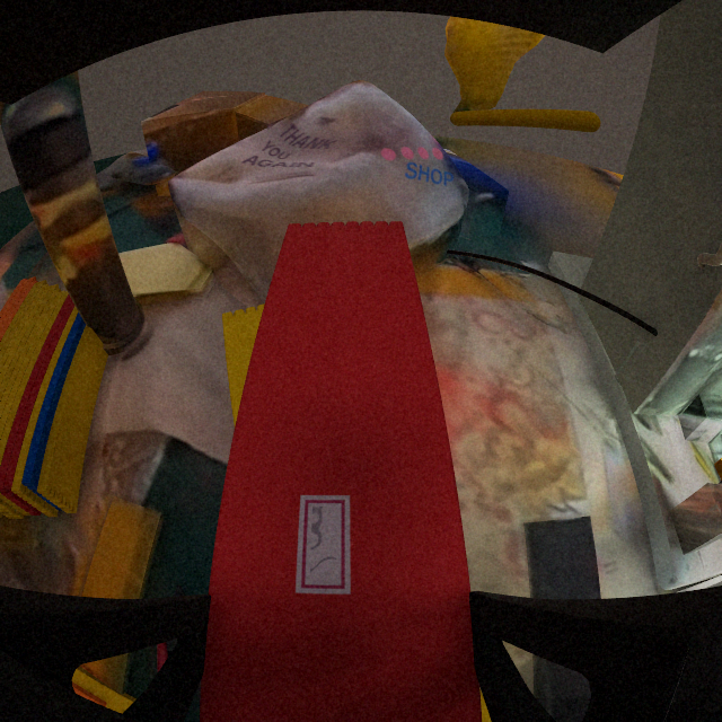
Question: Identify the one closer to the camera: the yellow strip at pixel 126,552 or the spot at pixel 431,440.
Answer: spot at pixel 431,440

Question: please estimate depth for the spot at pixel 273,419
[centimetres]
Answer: 13

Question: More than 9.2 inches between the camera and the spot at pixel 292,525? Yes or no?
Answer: No

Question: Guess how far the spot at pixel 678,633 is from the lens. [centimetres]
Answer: 2

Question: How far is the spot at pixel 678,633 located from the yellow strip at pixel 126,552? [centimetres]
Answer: 25

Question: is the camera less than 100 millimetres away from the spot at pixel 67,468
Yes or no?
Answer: No

